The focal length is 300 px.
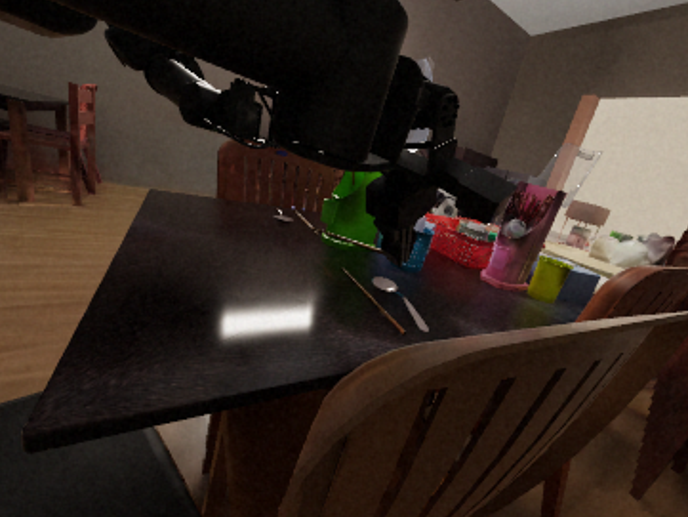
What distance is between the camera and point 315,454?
3.71 inches

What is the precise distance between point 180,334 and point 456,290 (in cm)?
50.8

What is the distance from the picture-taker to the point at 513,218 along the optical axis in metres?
0.707

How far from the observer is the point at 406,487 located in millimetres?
188

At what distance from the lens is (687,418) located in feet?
2.614

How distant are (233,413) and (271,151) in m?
0.833

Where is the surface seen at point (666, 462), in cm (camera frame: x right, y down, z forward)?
(114.9, 72.6, 83.8)

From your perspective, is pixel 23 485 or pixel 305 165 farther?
pixel 305 165

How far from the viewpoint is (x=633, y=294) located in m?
0.407

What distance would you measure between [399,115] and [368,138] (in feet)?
0.172

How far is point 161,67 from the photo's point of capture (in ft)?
2.298

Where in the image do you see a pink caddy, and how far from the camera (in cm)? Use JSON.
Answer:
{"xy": [502, 275], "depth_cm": 70.1}

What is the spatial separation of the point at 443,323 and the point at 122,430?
399 mm

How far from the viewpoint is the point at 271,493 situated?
471 millimetres

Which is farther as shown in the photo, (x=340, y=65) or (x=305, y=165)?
(x=305, y=165)

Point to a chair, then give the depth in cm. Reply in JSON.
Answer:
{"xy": [317, 483], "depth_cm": 16.9}

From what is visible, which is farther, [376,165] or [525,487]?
[525,487]

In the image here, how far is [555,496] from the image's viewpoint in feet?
2.396

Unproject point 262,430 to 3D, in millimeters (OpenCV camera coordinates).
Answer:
(-130, 305, 569)
